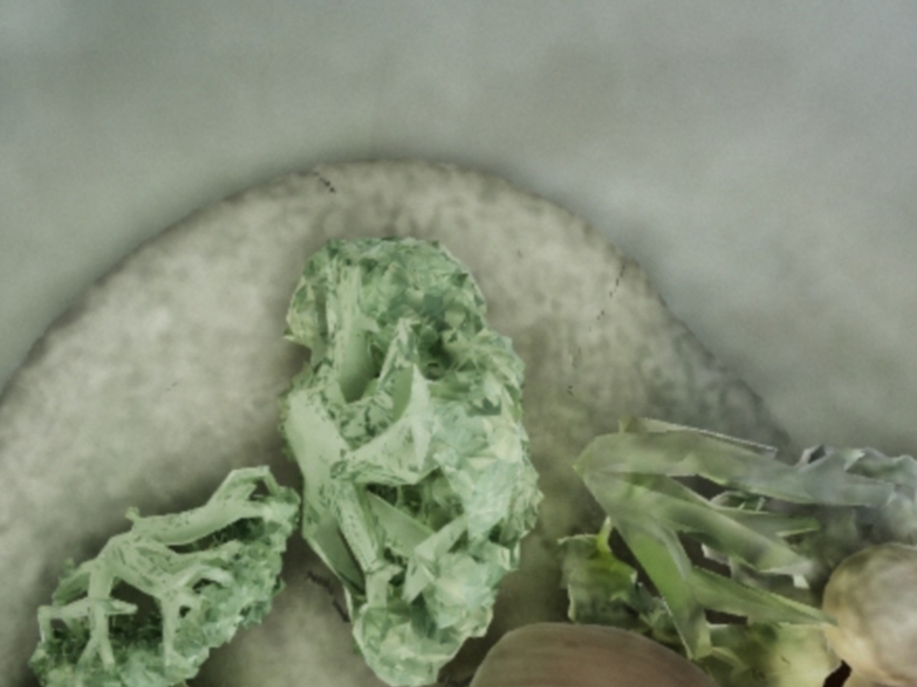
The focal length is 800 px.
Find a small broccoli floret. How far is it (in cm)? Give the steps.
Location: (128, 652)
Edge pixels: (41, 685), (294, 488)
Span in the image = √((294 - 41)² + (685 - 488)²) = 321 px
Physical span ≈ 4.4 cm
Depth = focal length · physical span / span in the image = 800 · 4.4 / 321 = 11.0 cm
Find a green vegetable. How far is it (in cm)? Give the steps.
Location: (406, 385)
Edge pixels: (378, 238), (439, 667)
Span in the image = √((439 - 378)² + (667 - 238)²) = 433 px
Physical span ≈ 6.2 cm
Depth = focal length · physical span / span in the image = 800 · 6.2 / 433 = 11.5 cm
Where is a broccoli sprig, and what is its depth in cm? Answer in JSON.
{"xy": [757, 675], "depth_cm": 11.9}
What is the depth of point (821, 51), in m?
0.107
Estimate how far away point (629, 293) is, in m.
0.158
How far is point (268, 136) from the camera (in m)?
0.130
